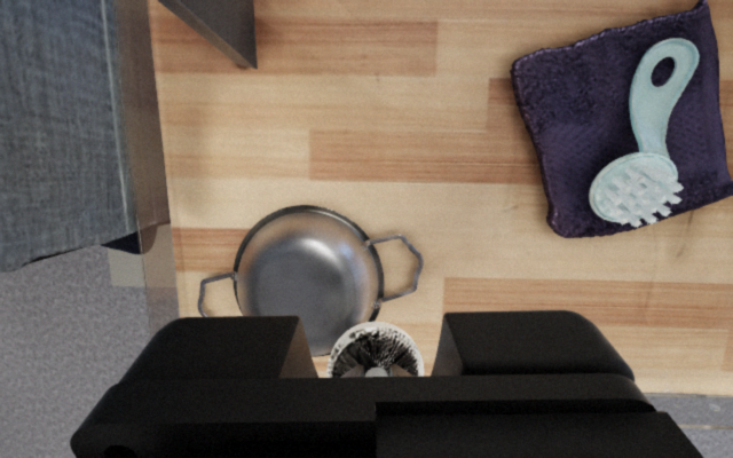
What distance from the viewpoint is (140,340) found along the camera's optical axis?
89.5 centimetres

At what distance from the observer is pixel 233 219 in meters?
0.218

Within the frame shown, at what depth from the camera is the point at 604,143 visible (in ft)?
0.643

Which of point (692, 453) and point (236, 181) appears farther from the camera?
point (236, 181)

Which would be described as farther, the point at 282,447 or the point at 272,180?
the point at 272,180

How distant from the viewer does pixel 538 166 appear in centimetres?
20.8

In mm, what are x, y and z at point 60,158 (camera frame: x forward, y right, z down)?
(166, -147, -34)

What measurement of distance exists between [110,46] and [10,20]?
57mm

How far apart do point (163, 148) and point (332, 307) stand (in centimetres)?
14.1

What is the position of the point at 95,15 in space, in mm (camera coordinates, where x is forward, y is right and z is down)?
(186, -145, -115)

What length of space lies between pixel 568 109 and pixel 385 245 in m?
0.129

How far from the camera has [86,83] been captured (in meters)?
0.181

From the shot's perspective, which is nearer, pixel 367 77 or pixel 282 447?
pixel 282 447

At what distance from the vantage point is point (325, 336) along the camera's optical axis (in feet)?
0.659

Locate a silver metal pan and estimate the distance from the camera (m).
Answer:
[293,275], 0.193 m

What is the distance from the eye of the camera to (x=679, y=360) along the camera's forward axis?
229 mm

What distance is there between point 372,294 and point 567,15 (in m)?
0.193

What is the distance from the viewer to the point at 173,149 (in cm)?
21.1
